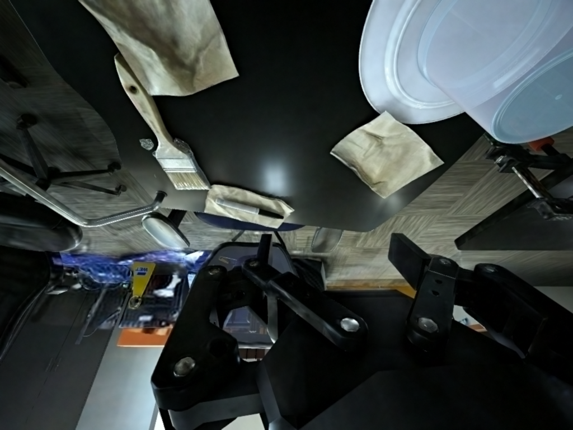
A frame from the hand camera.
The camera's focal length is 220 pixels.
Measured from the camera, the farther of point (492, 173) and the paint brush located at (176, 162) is point (492, 173).
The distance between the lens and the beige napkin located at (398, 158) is 333 mm.
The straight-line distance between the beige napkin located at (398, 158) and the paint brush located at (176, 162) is 337 mm.
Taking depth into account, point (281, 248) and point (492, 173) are 1449 mm apart.
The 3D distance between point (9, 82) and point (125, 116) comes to 1188 mm.
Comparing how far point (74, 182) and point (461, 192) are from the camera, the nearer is point (74, 182).
